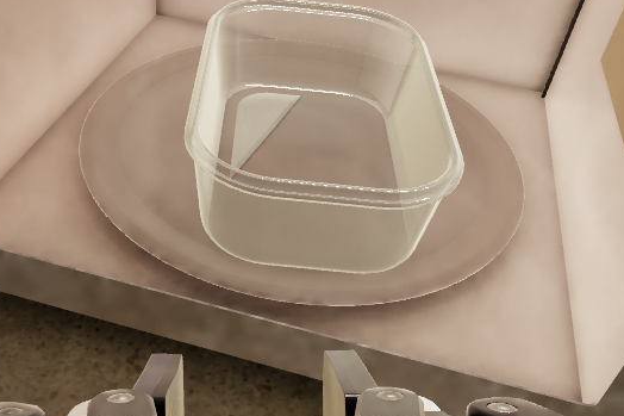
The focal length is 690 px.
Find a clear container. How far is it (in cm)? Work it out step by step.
Position in the image: (279, 233)
Opposite edges: (185, 122), (460, 150)
Apparent span = √((460 - 185)² + (150 - 122)²) = 276 px
Real span ≈ 13.0 cm
Distance = focal length · real span / apparent span = 690 · 13.0 / 276 = 32.5 cm
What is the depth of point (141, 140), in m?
0.413
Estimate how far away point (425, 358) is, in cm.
31.8
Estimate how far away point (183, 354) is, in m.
0.365
